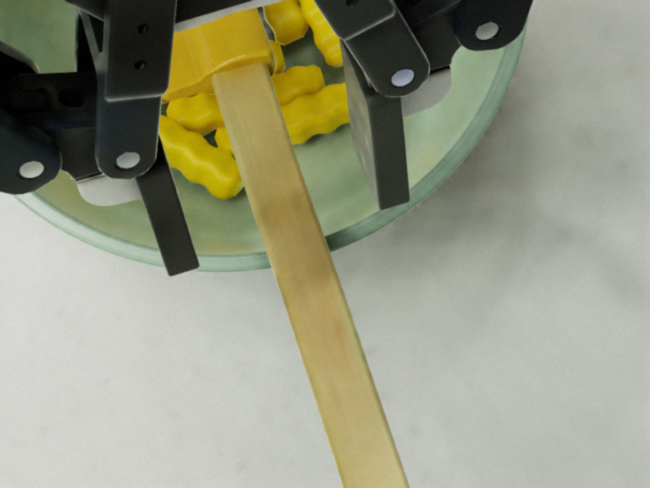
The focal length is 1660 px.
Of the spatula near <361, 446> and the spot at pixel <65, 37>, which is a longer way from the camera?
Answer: the spot at pixel <65, 37>
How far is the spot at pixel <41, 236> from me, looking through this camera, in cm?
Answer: 52.4 centimetres
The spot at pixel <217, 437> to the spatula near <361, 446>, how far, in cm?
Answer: 14.5 centimetres
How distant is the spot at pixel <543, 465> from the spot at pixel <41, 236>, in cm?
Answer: 17.2 centimetres
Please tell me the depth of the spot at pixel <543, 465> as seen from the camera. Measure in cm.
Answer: 50.8 centimetres
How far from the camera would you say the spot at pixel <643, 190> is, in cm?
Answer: 52.6 centimetres
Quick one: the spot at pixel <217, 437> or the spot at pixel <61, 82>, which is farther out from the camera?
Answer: the spot at pixel <217, 437>
